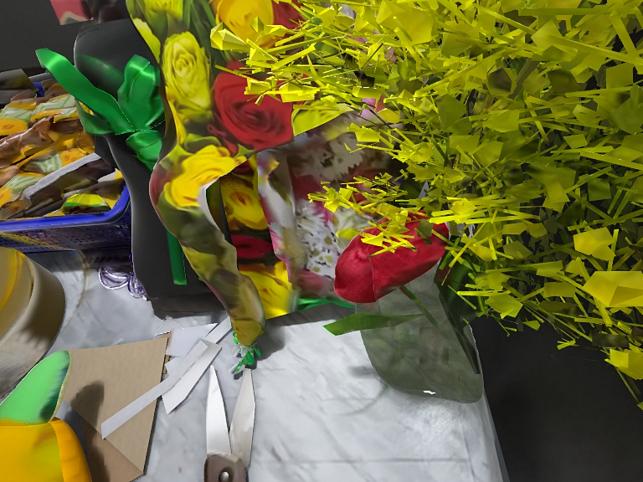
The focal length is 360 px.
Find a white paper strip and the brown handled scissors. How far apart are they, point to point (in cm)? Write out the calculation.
White paper strip: at (112, 425), depth ≈ 29.4 cm
Brown handled scissors: at (220, 448), depth ≈ 27.7 cm
Difference in the image plane ≈ 9.4 cm
Depth difference = 29.4 − 27.7 = 1.7 cm
Total distance = √(difference in the image plane² + depth difference²) = √(9.4² + 1.7²) = 9.6 cm
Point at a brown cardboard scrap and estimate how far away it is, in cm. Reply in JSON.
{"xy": [110, 390], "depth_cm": 31.1}
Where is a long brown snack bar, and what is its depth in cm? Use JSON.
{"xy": [23, 141], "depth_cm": 35.4}
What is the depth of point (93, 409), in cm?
30.3
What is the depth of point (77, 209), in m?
0.341
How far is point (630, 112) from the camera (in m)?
0.089
